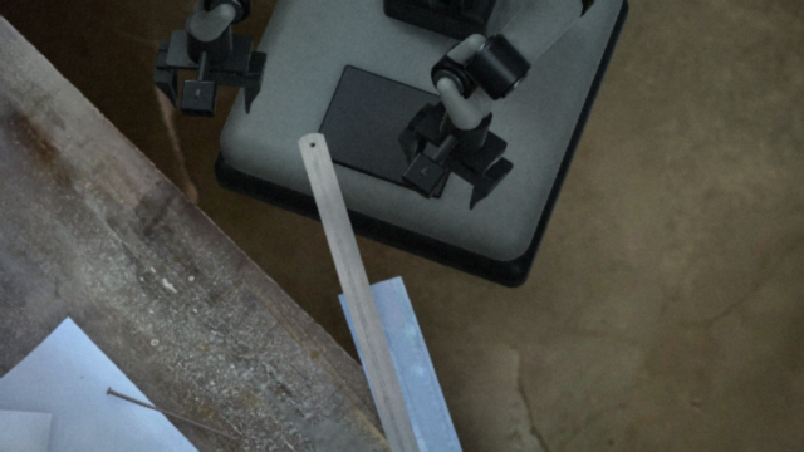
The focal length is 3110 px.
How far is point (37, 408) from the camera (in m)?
3.49
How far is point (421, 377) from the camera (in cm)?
349.8
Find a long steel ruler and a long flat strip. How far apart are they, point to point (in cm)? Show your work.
Long steel ruler: at (396, 403), depth ≈ 348.5 cm
Long flat strip: at (418, 386), depth ≈ 349.4 cm
Offset in the image plane ≈ 3.2 cm
Depth offset = 349.4 - 348.5 = 0.9 cm
Straight-line distance = √(offset in the image plane² + depth offset²) = √(3.2² + 0.9²) = 3.3 cm
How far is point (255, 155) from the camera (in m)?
4.46
